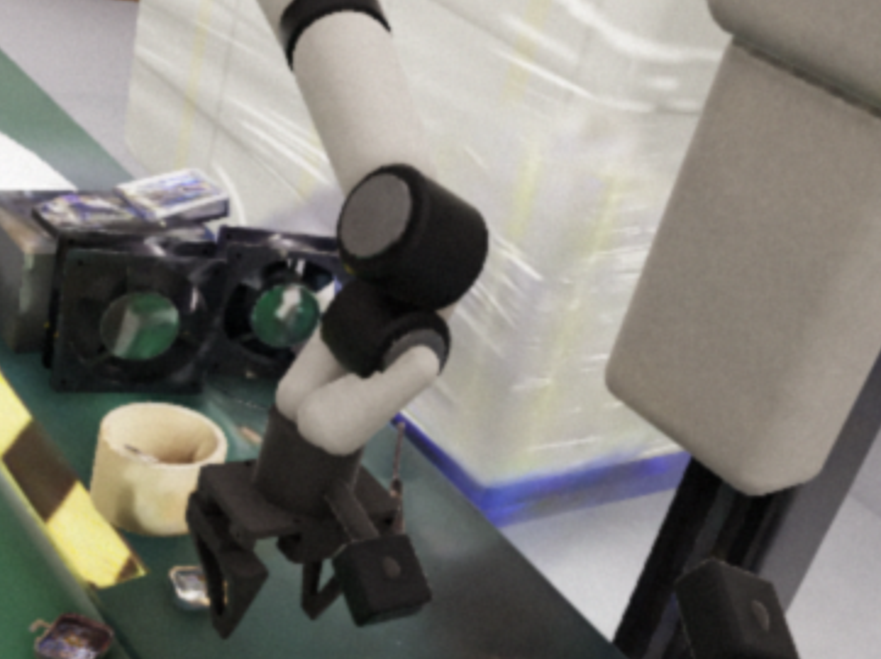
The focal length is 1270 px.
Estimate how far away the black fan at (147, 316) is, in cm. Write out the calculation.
Real size ≈ 13.0 cm
Endpoints: (48, 308), (216, 322)
Size in pixels = sqrt((216 - 48)^2 + (322 - 308)^2) = 169 px
Depth = focal length * real size / size in pixels = 1270 * 13.0 / 169 = 97.7 cm
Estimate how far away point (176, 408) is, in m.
0.93
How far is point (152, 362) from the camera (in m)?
1.04
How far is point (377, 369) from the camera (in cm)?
67.5
